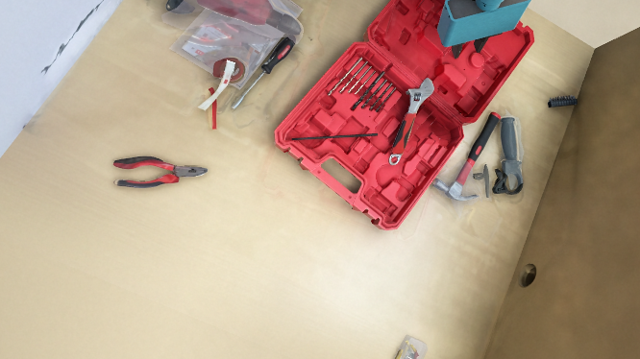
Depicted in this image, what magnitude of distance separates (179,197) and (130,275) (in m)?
0.164

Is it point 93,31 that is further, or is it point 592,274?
point 93,31

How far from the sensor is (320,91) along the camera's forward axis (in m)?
0.891

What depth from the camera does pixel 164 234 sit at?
0.836 metres

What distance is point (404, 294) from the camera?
907 millimetres

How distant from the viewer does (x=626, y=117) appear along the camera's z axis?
0.843 metres

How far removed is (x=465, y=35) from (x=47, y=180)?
2.609 ft

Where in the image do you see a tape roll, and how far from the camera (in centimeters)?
(223,64), 85.0 centimeters

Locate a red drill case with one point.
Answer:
[462, 97]

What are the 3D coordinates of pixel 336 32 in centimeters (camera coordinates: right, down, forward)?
(3.6, -31.2, 93.3)

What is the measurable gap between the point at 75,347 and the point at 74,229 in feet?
0.671

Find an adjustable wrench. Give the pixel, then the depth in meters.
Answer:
(402, 137), 0.893 meters

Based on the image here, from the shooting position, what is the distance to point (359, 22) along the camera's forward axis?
944mm

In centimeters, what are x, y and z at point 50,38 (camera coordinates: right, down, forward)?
(-43.2, -22.6, 72.8)

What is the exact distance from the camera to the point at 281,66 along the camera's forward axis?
2.967ft

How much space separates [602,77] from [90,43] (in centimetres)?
107.3

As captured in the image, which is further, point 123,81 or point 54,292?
point 123,81

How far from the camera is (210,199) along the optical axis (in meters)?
0.857

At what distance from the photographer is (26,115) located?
31.32 inches

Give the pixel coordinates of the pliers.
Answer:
(134, 161)

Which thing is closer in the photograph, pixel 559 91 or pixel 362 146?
pixel 362 146

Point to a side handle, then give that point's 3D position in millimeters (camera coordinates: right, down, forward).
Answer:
(512, 145), at (423, -75, 950)
